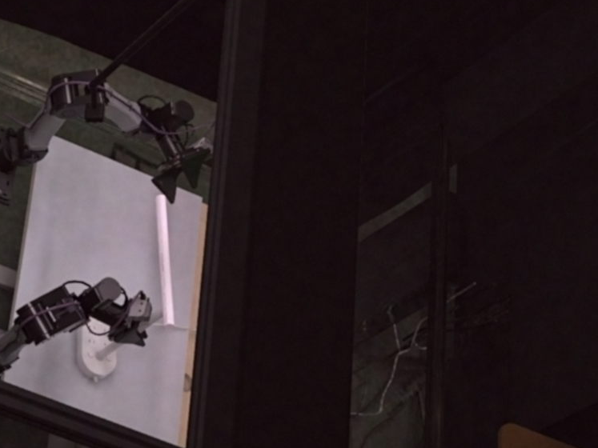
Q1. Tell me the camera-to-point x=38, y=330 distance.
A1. 4.17 metres

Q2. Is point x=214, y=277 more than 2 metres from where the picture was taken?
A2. yes

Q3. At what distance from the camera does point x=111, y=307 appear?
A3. 4.50 metres

